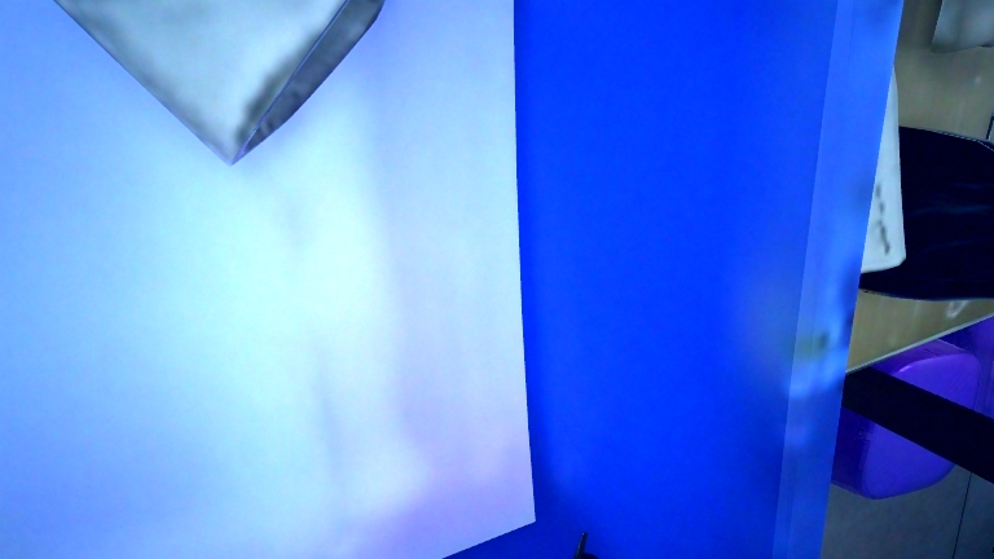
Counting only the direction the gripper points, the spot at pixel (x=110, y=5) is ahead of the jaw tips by 0.063 meters.
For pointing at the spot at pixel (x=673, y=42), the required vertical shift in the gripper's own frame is up.
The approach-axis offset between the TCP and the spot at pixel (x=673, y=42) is 0.077 meters.
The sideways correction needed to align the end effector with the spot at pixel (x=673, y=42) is 0.046 meters right.
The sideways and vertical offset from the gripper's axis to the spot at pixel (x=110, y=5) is 0.081 meters left and 0.095 meters up.
